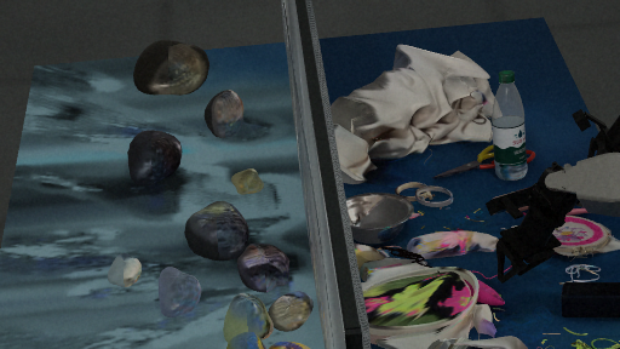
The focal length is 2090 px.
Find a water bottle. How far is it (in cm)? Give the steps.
Position in the image: (509, 169)
Edges: (505, 83), (511, 180)
Size in pixels = √((511 − 505)² + (180 − 83)²) = 97 px
Actual size ≈ 20.5 cm
Distance from the camera = focal length × actual size ÷ size in pixels = 2090 × 20.5 ÷ 97 = 441.7 cm
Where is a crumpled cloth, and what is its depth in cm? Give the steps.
Position in the image: (419, 79)
Edges: (333, 102), (471, 58)
Size in pixels = √((471 − 333)² + (102 − 58)²) = 145 px
Actual size ≈ 31.3 cm
Distance from the camera = focal length × actual size ÷ size in pixels = 2090 × 31.3 ÷ 145 = 451.2 cm
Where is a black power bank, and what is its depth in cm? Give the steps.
Position in the image: (591, 303)
Edges: (590, 282), (590, 317)
Size in pixels = 317 − 282 = 35 px
Actual size ≈ 6.5 cm
Distance from the camera = focal length × actual size ÷ size in pixels = 2090 × 6.5 ÷ 35 = 388.1 cm
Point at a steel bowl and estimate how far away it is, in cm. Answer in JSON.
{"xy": [373, 222], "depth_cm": 419.8}
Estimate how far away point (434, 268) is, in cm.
389.1
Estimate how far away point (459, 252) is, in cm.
403.5
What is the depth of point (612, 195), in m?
3.564
